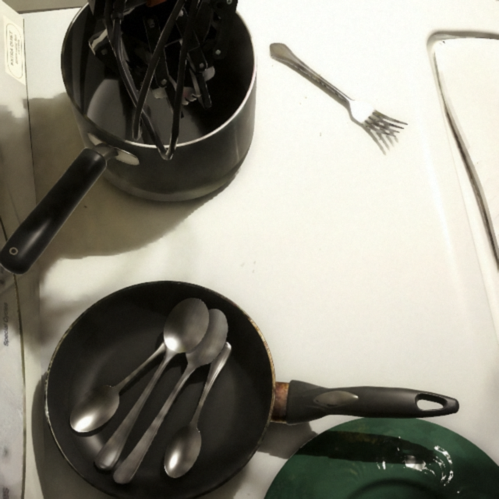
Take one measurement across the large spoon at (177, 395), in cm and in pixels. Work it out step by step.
Physical span ~ 17.4 cm
Edges: (126, 484), (224, 314)
Span in pixels = sqrt((224 - 126)**2 + (484 - 314)**2) = 196 px
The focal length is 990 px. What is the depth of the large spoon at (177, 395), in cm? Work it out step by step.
Depth = focal length * physical span / span in pixels = 990 * 17.4 / 196 = 87.9 cm
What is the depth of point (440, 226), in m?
0.977
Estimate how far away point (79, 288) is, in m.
0.954
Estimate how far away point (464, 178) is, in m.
1.032
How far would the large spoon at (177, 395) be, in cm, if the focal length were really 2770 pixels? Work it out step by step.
Depth = focal length * physical span / span in pixels = 2770 * 17.4 / 196 = 245.9 cm
